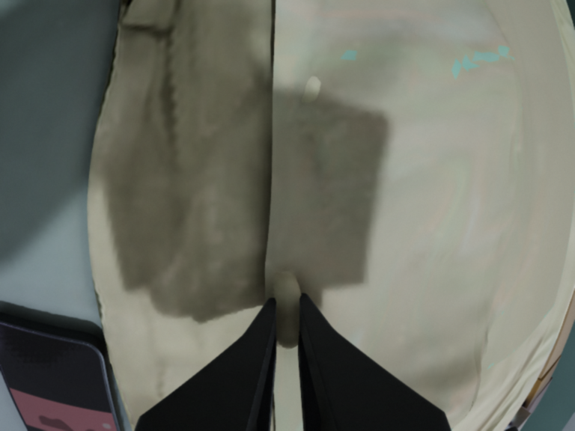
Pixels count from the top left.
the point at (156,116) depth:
3.9 inches
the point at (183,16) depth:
3.2 inches
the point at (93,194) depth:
3.7 inches
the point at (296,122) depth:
3.9 inches
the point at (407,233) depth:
4.1 inches
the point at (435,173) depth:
3.6 inches
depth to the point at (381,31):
3.4 inches
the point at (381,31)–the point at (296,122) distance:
2.0 inches
